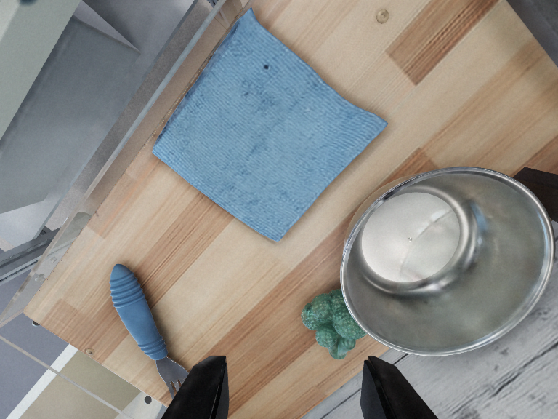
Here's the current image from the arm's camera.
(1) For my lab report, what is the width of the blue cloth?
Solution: About 4.3 in
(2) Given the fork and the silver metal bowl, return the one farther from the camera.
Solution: The fork
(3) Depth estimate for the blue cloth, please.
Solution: About 7.1 in
